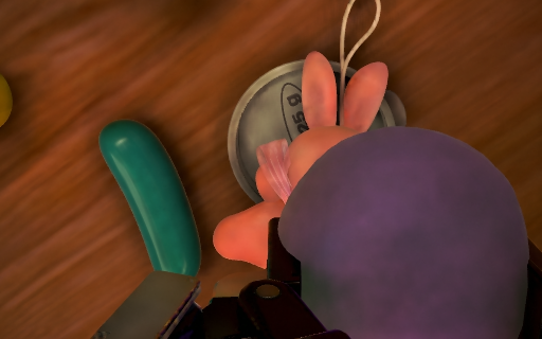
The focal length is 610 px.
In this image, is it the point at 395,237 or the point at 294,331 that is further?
the point at 395,237

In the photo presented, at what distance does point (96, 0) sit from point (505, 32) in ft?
0.509

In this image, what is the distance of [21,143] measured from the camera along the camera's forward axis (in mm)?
250

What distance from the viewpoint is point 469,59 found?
23.5 centimetres

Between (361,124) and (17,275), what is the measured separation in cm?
16.3

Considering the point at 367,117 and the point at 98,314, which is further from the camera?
the point at 98,314

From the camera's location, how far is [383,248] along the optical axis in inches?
5.02

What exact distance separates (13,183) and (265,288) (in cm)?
17.3

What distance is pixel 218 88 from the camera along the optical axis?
0.241 metres

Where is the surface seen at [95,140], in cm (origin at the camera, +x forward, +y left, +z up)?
(24.9, 7.1, 1.2)

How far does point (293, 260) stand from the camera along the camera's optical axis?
0.137 m

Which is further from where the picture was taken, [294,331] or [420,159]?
[420,159]

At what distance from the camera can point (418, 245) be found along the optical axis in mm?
127

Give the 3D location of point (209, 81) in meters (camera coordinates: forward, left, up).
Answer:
(0.240, 0.024, 0.035)

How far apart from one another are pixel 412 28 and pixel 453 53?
1.9cm

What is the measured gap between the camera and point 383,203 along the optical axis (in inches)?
5.13

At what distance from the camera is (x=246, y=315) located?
11.5 centimetres
